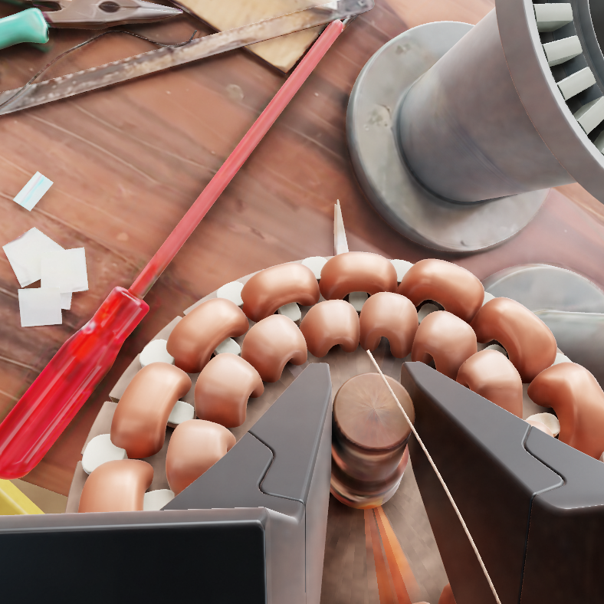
[request] Which is nearer in depth, the grey wire spool stand at 596,70 or the hacksaw blade at 215,46?
[reply] The grey wire spool stand, I think.
[request] Can you measure the hacksaw blade at 215,46 to the small white paper square at 31,306 in cm?
[reply] That's roughly 17.4 cm.
[request] Which has the larger distance to the camera, the spot at 434,545 or the spot at 182,241?
[reply] The spot at 182,241 lies farther out.
[request] Give the depth of the small white paper square at 31,306 relative to the camera. Answer in cm.
[reply] Roughly 27.2 cm from the viewpoint.
[request] Let me know the depth of the long red handled screwdriver at 18,444. Answer in cm.
[reply] Looks like 25.6 cm.
[request] What's the range from the camera to the spot at 86,112 in cm?
[reply] 27.3 cm, roughly.
